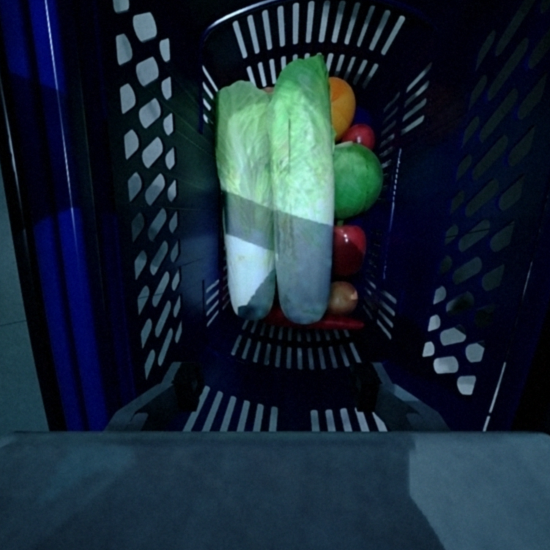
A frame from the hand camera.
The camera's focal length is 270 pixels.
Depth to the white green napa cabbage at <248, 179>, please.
320 millimetres from the camera.

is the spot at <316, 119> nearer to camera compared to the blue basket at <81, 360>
No.

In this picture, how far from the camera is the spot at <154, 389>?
Roughly 118 millimetres from the viewpoint.

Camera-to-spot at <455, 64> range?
The camera is 227 millimetres from the spot at <455, 64>.

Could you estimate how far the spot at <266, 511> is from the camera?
Estimated at 69 millimetres.

